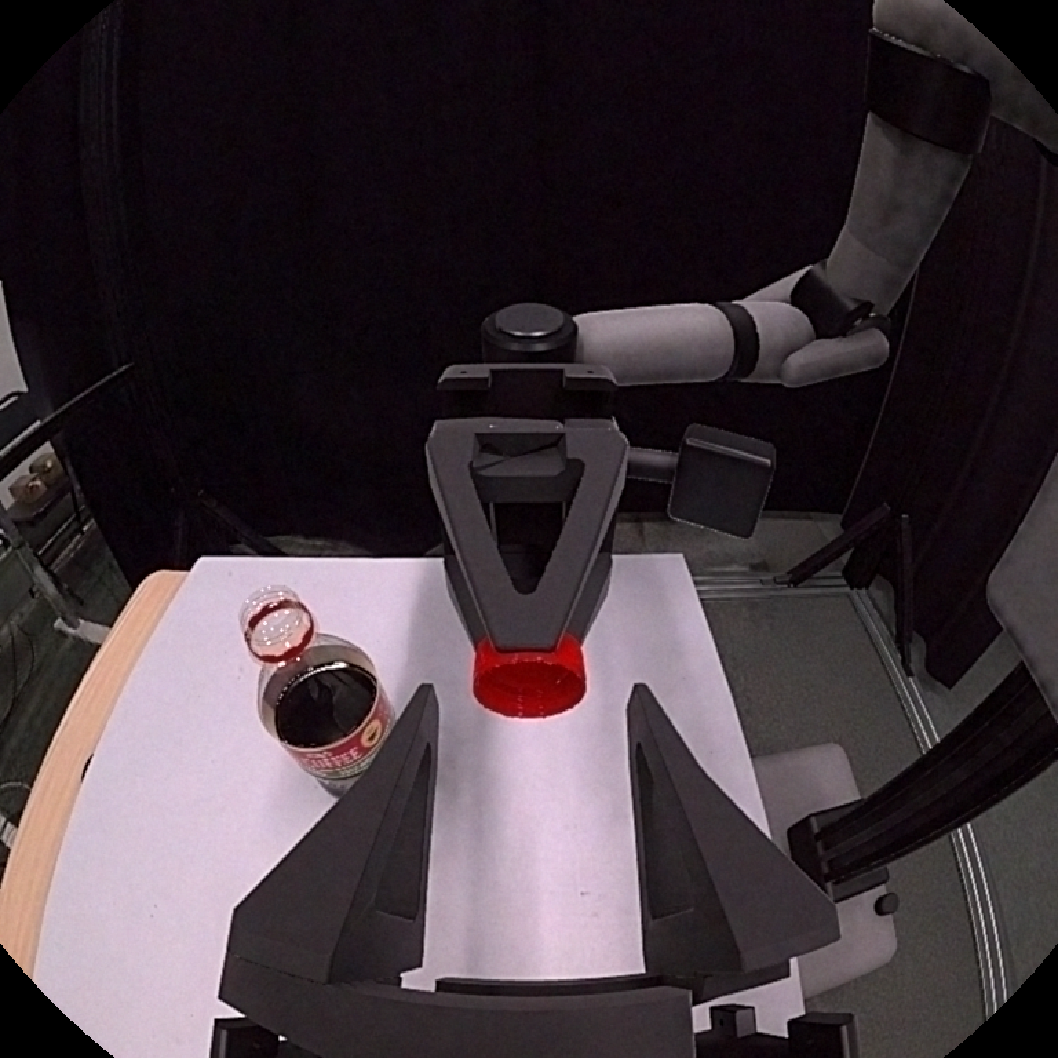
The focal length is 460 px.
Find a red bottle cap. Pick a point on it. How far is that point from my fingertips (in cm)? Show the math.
Where the fingertips would meet: pixel (533, 696), depth ≈ 11.7 cm
Red bottle cap: pixel (531, 681), depth ≈ 12.8 cm
Forward = object depth - fingertip depth = 12.8 - 11.7 = 1.1 cm
Right of the fingertips ≈ -0.1 cm
Down from the fingertips ≈ 0.0 cm
Straight-line distance = √(forward² + right² + down²) = √(1.1² + (-0.1)² + 0.0²) = 1.1 cm
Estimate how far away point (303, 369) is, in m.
1.03
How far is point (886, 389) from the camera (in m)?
1.19
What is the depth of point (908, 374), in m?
1.03
